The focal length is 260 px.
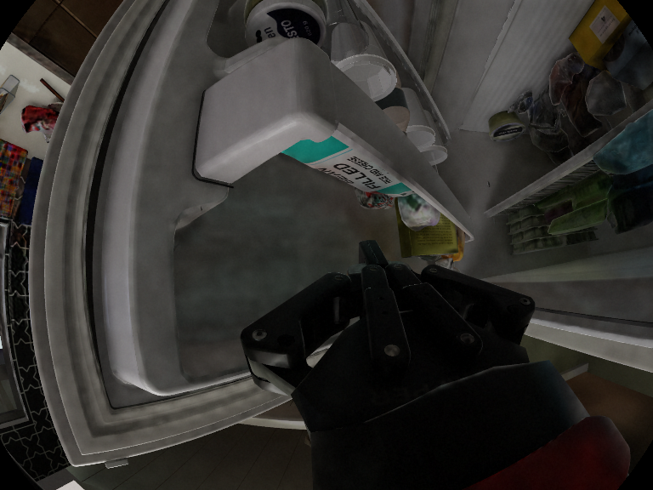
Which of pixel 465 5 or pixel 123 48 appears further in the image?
pixel 465 5

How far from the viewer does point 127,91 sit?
0.118 m

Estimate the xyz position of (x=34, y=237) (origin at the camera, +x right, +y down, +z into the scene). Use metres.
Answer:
(-0.160, -0.004, 0.078)

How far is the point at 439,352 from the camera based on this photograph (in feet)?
0.247

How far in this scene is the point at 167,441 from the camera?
117 millimetres

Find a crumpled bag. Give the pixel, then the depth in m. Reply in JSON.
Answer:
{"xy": [540, 121], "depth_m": 0.458}

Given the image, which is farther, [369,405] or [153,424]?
[153,424]

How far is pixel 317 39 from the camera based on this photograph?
0.188m

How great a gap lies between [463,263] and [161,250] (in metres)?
0.688

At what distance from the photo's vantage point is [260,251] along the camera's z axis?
21.4 centimetres

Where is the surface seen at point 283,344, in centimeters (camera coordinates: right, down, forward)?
(-1.4, 3.2, 7.9)

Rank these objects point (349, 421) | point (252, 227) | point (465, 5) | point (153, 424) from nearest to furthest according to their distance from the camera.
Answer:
point (349, 421) < point (153, 424) < point (252, 227) < point (465, 5)

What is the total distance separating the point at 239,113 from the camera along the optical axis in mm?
98

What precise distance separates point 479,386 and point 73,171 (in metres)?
0.182

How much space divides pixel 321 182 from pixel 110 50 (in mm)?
253

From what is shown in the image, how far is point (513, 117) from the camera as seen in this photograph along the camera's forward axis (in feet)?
1.710

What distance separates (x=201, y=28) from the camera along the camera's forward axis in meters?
0.115

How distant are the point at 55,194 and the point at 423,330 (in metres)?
0.182
